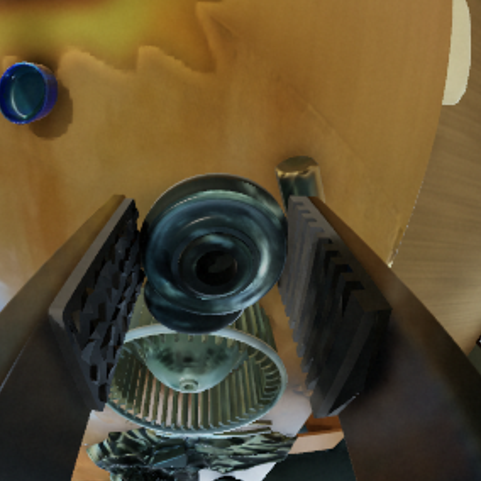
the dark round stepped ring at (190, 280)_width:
1.2 in.
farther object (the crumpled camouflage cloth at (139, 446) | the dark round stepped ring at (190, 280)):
The crumpled camouflage cloth.
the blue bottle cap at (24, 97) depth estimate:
6.4 in.
